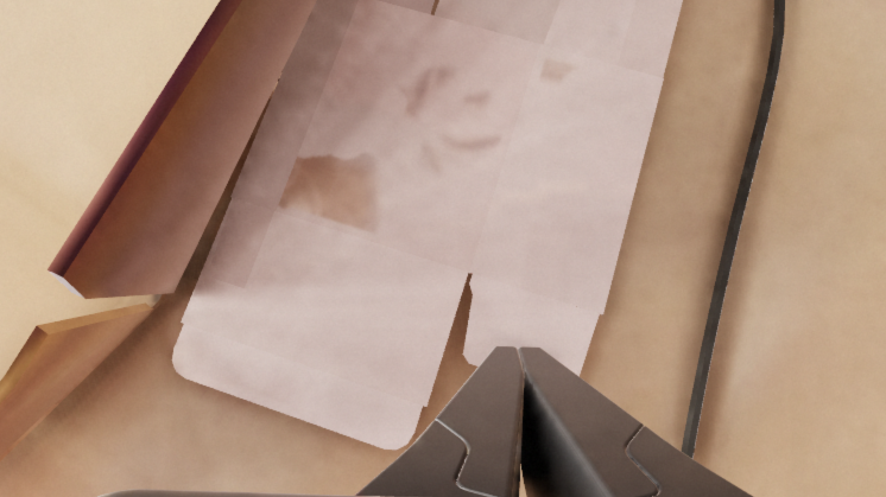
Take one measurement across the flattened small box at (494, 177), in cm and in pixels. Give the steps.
True size ≈ 12.5 cm
Endpoints: (272, 98), (625, 224)
Size in the image = √((625 − 272)² + (224 − 98)²) = 375 px
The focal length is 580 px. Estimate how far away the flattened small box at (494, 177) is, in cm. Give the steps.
Distance = focal length × true size / size in the image = 580 × 12.5 / 375 = 19.3 cm
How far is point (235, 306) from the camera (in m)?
0.182
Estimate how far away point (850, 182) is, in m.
0.188
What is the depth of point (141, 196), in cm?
11.7
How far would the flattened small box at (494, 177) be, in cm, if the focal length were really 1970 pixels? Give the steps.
Distance = focal length × true size / size in the image = 1970 × 12.5 / 375 = 65.7 cm
